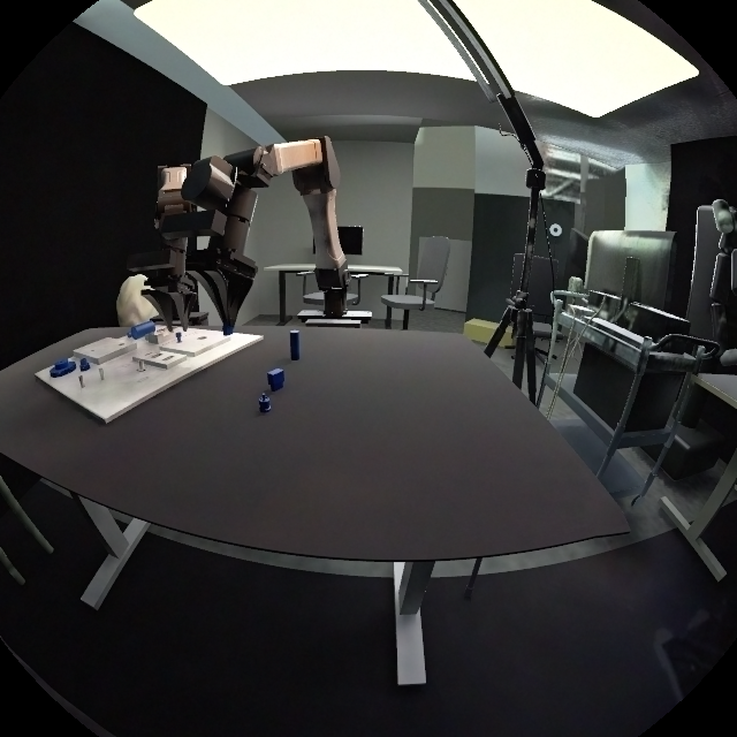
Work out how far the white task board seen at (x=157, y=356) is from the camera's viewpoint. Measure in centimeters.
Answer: about 49 cm
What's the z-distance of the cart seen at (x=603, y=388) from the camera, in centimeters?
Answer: about 97 cm
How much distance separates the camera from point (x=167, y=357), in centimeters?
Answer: about 48 cm
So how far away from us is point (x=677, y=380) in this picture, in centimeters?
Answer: about 78 cm
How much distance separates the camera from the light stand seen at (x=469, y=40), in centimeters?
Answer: about 38 cm
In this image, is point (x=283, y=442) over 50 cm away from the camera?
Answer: no
